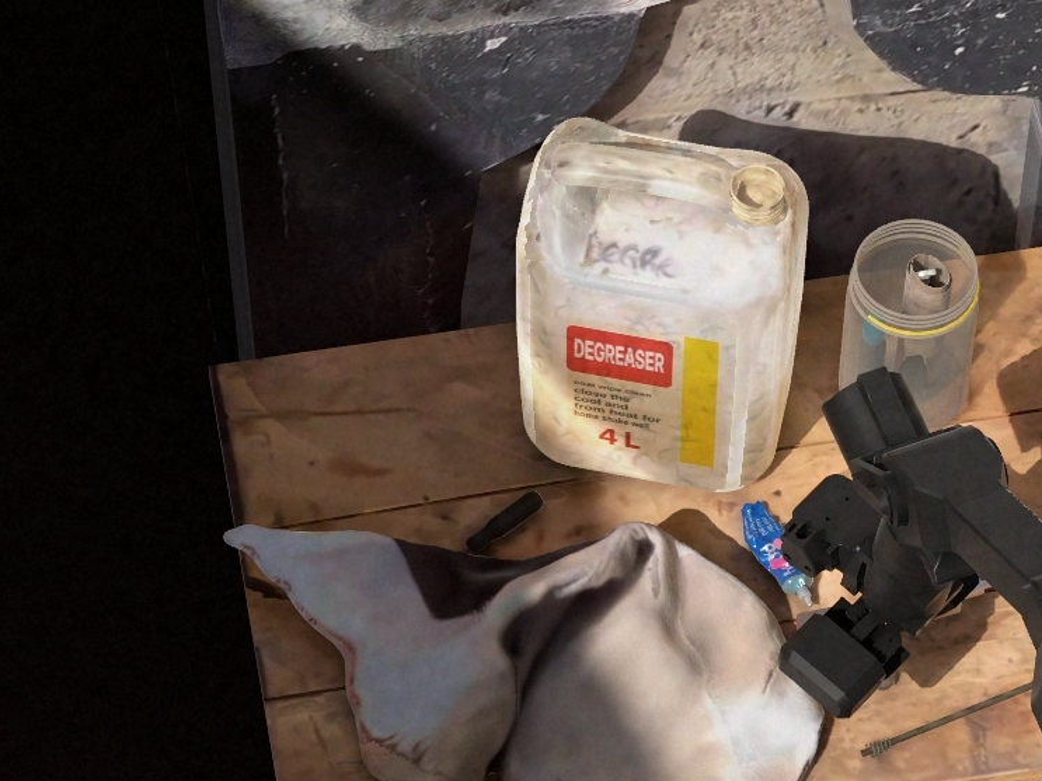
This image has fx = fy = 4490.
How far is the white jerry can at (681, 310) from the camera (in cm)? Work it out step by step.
True size ~ 19.3 cm
Edges: (516, 280), (797, 331)
Size in the image = sqrt((797 - 516)**2 + (331 - 280)**2) = 286 px
Depth = focal length * true size / size in the image = 4490 * 19.3 / 286 = 303.0 cm
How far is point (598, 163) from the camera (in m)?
2.952
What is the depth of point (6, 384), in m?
4.225
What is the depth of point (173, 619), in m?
4.082
